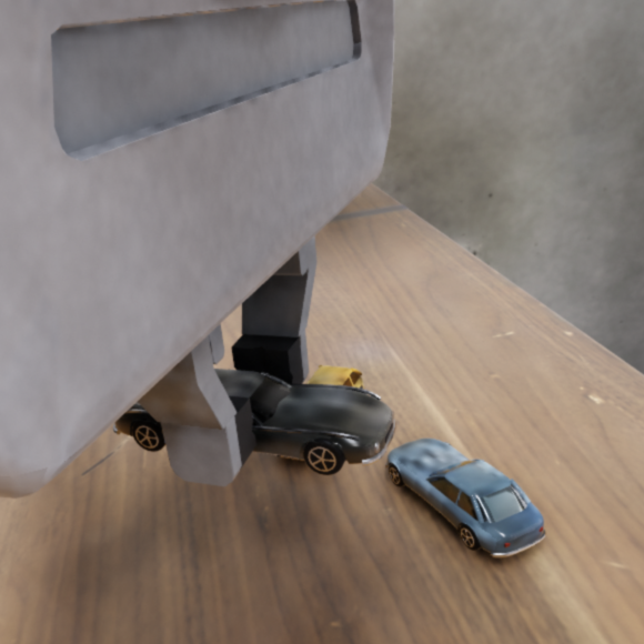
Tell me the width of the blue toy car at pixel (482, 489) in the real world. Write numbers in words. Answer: Twenty-seven millimetres.
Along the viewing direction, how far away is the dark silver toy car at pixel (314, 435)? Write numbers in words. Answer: One hundred seventy millimetres.
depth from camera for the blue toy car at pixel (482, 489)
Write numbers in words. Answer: Two hundred fifty-two millimetres.
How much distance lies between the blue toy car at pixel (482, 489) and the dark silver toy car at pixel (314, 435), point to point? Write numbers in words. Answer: One hundred ten millimetres.
